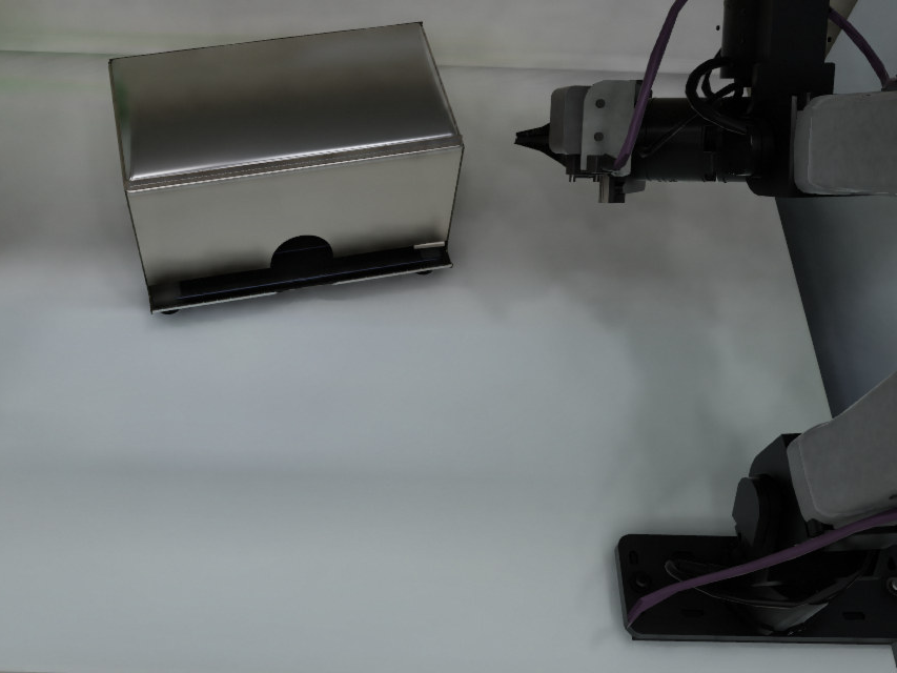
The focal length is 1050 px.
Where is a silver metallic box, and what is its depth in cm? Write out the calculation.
Position in the image: (282, 104)
Edges: (115, 128), (443, 84)
Apparent size = √((443 − 115)² + (128 − 84)²) = 331 px
Actual size ≈ 23.4 cm
Depth = focal length × actual size ÷ apparent size = 1050 × 23.4 ÷ 331 = 74.2 cm
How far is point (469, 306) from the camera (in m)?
0.85
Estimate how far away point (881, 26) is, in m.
0.87
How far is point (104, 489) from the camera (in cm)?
76.0
